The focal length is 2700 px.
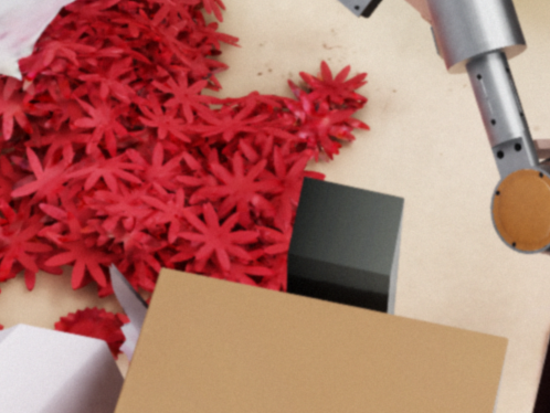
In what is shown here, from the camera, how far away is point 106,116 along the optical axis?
219.5 cm

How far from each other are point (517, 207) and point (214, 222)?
32.8cm

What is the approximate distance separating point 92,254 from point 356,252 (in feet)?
1.035

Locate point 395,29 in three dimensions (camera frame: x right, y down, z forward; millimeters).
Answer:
(105, -153, 2335)

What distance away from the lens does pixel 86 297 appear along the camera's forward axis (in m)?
2.156

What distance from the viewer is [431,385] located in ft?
6.040

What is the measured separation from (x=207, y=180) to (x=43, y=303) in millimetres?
165

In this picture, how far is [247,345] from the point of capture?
73.27 inches

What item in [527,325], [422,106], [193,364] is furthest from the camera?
[422,106]

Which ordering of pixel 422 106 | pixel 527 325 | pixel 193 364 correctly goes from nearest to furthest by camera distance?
1. pixel 193 364
2. pixel 527 325
3. pixel 422 106

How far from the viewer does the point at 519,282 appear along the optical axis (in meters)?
2.170

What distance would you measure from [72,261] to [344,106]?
0.291 metres

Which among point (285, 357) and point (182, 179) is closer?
point (285, 357)

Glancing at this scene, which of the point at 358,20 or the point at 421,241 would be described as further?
the point at 358,20

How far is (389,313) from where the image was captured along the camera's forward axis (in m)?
1.952

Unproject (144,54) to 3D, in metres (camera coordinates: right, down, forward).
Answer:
(-0.110, -0.127, 2.262)

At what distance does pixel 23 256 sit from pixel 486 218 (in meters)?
0.378

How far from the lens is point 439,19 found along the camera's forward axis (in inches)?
75.59

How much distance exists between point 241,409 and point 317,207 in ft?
0.565

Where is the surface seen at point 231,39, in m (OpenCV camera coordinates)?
(-0.037, -0.144, 2.319)

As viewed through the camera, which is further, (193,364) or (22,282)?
(22,282)

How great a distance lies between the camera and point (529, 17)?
234.5 centimetres

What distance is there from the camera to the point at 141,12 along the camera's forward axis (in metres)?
2.240
